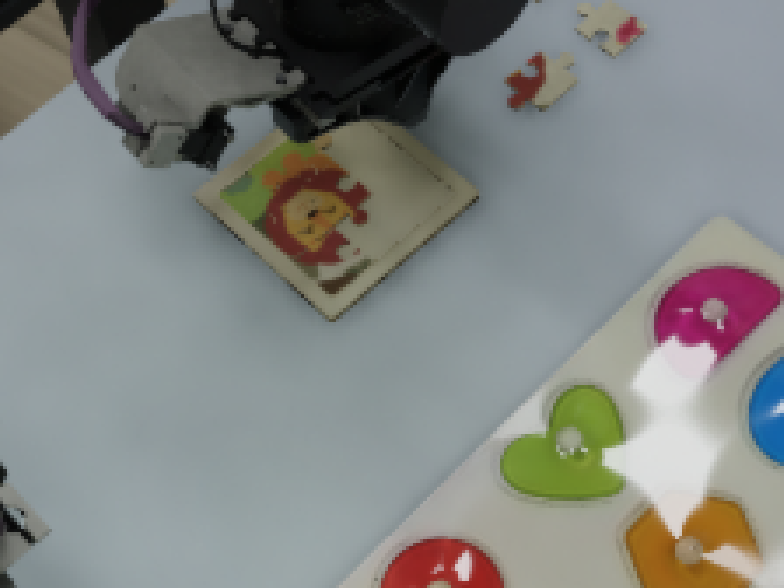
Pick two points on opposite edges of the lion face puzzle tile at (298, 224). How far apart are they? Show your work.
Real size ≈ 3.8 cm
Endpoints: (274, 244), (328, 201)
Size in pixels = √((328 - 274)² + (244 - 201)²) = 69 px
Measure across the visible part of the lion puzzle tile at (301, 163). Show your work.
Real size ≈ 3.7 cm
Endpoints: (262, 167), (331, 161)
Size in pixels = √((331 - 262)² + (167 - 161)²) = 69 px
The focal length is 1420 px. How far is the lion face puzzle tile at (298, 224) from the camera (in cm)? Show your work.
Depth = focal length × real size / size in pixels = 1420 × 3.8 / 69 = 78.2 cm
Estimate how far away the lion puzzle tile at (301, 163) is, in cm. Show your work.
Depth = focal length × real size / size in pixels = 1420 × 3.7 / 69 = 76.1 cm
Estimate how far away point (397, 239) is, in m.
0.752
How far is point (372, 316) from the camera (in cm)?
73.4
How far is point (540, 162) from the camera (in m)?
0.777
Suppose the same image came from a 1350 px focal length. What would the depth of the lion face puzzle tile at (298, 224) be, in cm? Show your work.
Depth = focal length × real size / size in pixels = 1350 × 3.8 / 69 = 74.3 cm
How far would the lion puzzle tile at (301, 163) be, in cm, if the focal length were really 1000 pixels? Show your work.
Depth = focal length × real size / size in pixels = 1000 × 3.7 / 69 = 53.6 cm
